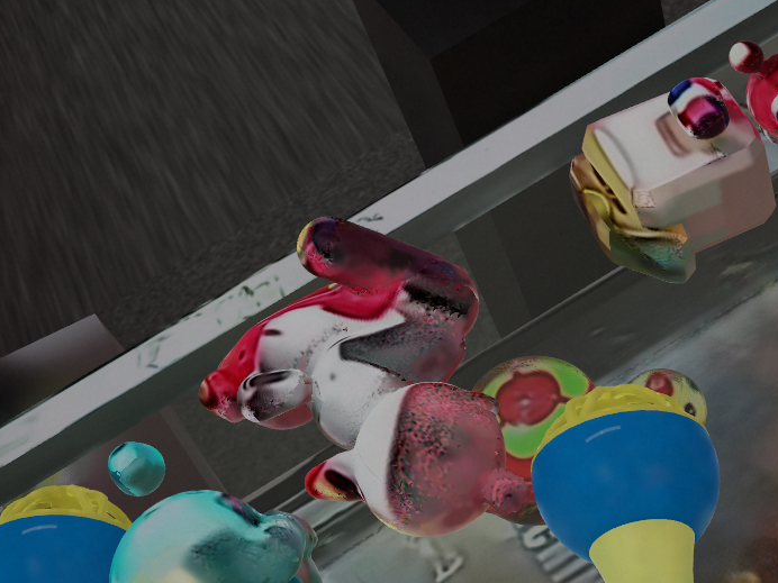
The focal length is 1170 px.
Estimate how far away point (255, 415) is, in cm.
45.9
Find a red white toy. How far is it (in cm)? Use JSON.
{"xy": [328, 356], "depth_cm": 45.8}
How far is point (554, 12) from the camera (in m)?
0.65
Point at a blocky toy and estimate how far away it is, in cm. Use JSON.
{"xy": [643, 209], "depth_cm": 45.6}
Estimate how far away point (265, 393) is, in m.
0.45
